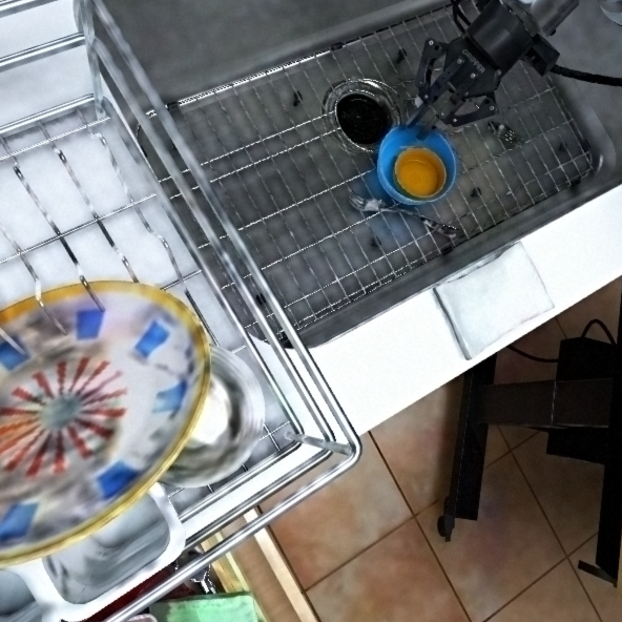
Work out how far the silver dish rack near (129, 612) is from the camera's viewpoint. Use a full sentence. The photo places the silver dish rack near (129, 612) at a depth of 305 millimeters.
camera to the spot at pixel (578, 348) longer than camera to the sink grid rack near (575, 182)? Yes.
What's the spatial distance between the silver dish rack near (129, 612) and the sink grid rack near (575, 182)? Use a full sentence. Taking depth into account, the silver dish rack near (129, 612) and the sink grid rack near (575, 182) are 862 millimeters apart.
In this picture, how far from the camera is the white flat square near (500, 302)? Use a full sentence. The estimated depth of the white flat square near (500, 302) from the camera is 519 millimeters.
If I drew a straight line from the spot at pixel (330, 559) to the white flat square near (500, 302), how long would it be? Use a full sentence. Taking depth into account, the spot at pixel (330, 559) and the white flat square near (500, 302) are 1062 millimeters apart.
Can you estimate how far the spot at pixel (371, 599) is from the spot at pixel (578, 348)? Reply in plain English. Straight-line distance, the spot at pixel (578, 348) to the spot at pixel (371, 599): 852 millimeters.
Tell me the distance between the spot at pixel (133, 23) and the spot at pixel (195, 128). Use a full sentence. Measured point to point, the spot at pixel (133, 23) and the spot at pixel (195, 128) are 168 millimeters apart.
distance camera the spot at pixel (371, 599)
Use a full sentence. From the lens, the spot at pixel (371, 599) is about 1343 millimeters away.
